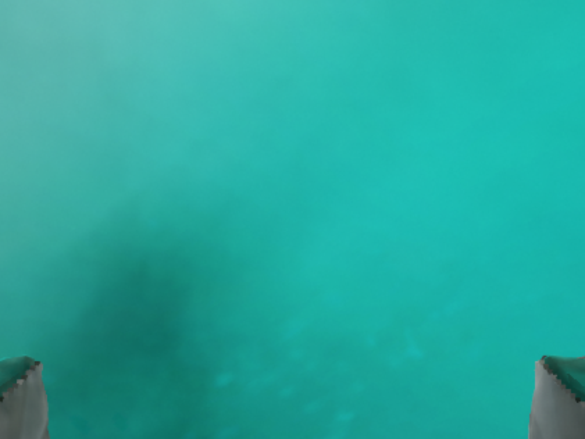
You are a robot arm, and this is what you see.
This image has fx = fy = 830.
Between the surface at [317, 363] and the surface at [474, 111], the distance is 8.4 centimetres.
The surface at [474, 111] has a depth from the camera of 20.4 centimetres.
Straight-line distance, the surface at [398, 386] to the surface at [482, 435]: 3.4 centimetres.
